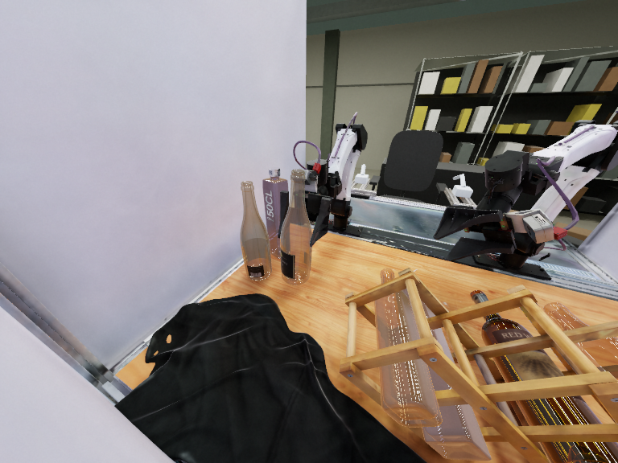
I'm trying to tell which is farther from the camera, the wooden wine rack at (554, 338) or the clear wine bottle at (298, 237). the clear wine bottle
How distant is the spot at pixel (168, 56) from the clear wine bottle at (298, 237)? 471 mm
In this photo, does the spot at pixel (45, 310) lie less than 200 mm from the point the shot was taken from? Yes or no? no
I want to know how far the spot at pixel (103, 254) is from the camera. 387 mm
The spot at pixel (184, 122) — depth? 471 mm
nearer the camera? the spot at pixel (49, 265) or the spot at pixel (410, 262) the spot at pixel (49, 265)
